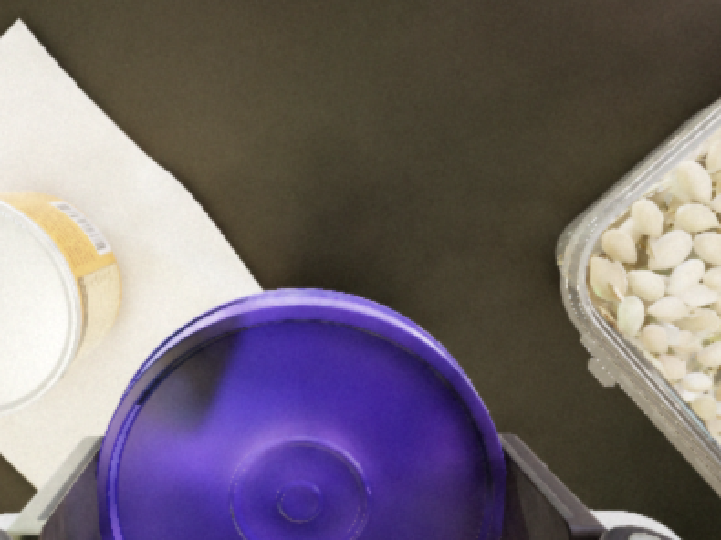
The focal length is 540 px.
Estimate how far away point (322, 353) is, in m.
0.11
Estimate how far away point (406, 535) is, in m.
0.12
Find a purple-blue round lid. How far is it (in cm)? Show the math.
Position in the image: (263, 495)
Edge pixels: (97, 478), (505, 478)
Apparent size = 505 - 97 = 408 px
Physical size: about 8.4 cm
Depth = focal length * physical size / apparent size = 540 * 8.4 / 408 = 11.1 cm
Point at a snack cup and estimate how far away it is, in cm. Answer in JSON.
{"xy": [2, 342], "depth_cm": 20.3}
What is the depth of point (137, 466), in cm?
11.3
